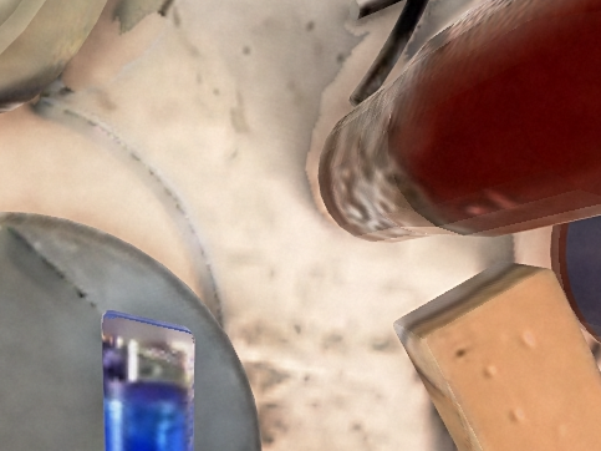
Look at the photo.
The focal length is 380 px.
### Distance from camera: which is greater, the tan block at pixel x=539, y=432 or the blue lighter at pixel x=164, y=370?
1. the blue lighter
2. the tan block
2. the tan block

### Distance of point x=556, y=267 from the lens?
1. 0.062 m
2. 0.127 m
2. 0.127 m

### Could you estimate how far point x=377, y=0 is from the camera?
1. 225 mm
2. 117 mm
2. 117 mm

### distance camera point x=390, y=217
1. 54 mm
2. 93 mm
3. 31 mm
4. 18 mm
2. 93 mm

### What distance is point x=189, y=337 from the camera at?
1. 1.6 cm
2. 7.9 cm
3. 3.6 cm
2. 7.9 cm

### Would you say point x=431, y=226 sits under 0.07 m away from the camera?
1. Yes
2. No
2. No

